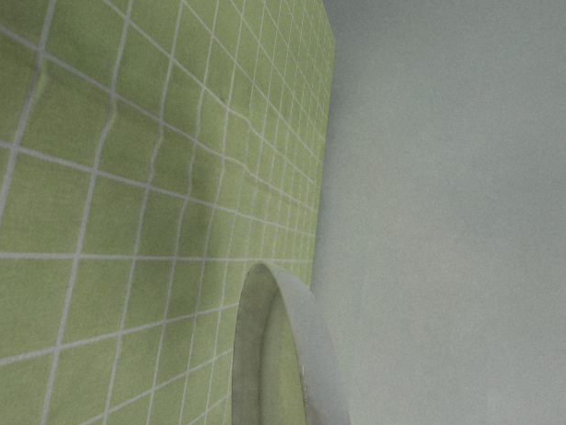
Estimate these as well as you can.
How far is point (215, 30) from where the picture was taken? about 298 mm
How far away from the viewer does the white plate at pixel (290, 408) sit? about 191 mm
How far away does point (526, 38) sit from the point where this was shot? about 541 mm
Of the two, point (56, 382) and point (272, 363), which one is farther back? point (272, 363)
